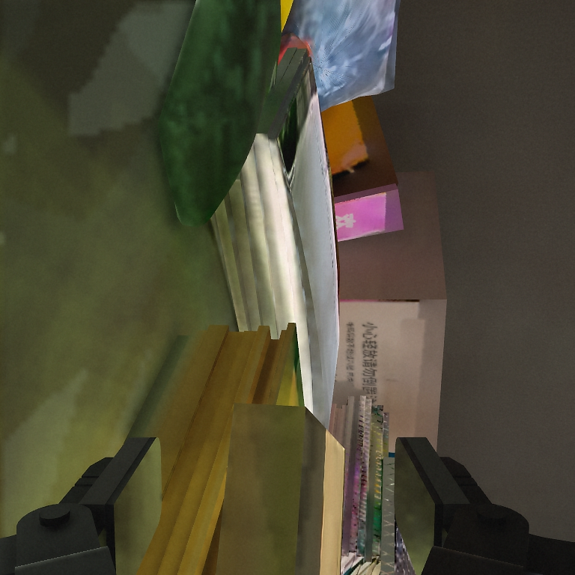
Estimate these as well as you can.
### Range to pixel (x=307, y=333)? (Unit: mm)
Estimated at 392 millimeters.

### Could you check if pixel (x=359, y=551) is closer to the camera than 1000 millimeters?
yes

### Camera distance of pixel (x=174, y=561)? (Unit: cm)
Approximately 16.8 centimeters.

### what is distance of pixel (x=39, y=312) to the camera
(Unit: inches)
Pixel (x=39, y=312) sits about 6.3 inches away.

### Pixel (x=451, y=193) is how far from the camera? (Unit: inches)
I'd say 55.2 inches.

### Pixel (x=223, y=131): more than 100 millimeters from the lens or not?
yes

